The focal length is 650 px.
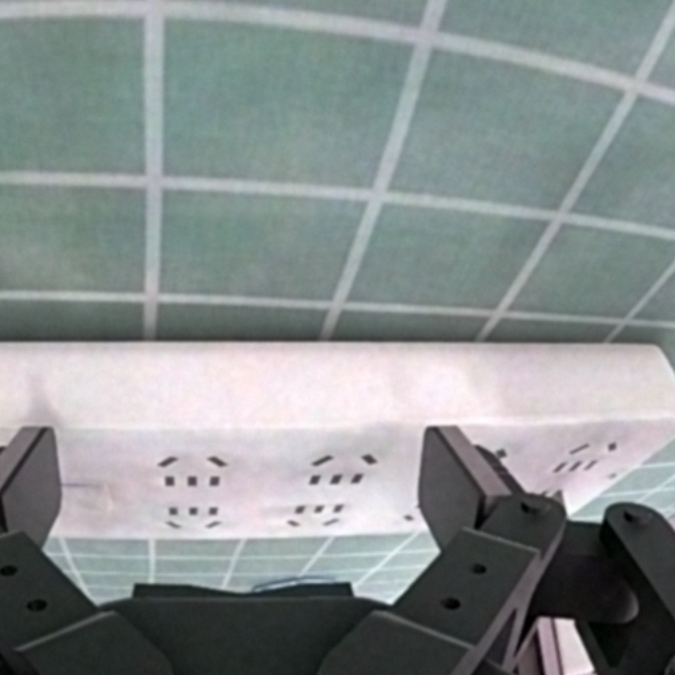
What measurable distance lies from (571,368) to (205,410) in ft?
0.353

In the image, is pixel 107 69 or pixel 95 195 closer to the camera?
pixel 107 69

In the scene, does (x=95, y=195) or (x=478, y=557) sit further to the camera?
(x=95, y=195)

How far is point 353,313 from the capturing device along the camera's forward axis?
173mm

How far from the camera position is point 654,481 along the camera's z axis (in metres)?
0.336

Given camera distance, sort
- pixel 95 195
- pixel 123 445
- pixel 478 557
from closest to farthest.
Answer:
pixel 478 557, pixel 95 195, pixel 123 445

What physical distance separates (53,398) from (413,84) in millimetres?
111

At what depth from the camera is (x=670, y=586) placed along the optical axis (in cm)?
8.5

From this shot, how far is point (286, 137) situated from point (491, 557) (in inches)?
3.30

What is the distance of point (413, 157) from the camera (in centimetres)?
13.1

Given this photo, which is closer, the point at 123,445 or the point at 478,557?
the point at 478,557

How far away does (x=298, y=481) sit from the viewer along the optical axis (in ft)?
0.614

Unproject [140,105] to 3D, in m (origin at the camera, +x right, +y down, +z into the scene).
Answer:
(-0.035, -0.043, 0.111)

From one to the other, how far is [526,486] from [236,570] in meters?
0.220

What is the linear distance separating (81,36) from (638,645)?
13.2 centimetres

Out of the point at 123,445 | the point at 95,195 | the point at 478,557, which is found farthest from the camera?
the point at 123,445

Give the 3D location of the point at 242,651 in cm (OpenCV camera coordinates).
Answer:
(-1.1, 3.8, 7.2)

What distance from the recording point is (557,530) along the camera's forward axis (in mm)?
101

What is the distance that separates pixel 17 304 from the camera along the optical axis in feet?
0.493

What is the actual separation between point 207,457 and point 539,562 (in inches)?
3.93

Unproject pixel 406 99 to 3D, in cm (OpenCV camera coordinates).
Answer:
(1.4, -4.5, 11.8)

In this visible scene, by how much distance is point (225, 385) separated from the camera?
162mm

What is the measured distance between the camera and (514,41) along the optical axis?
4.32 inches
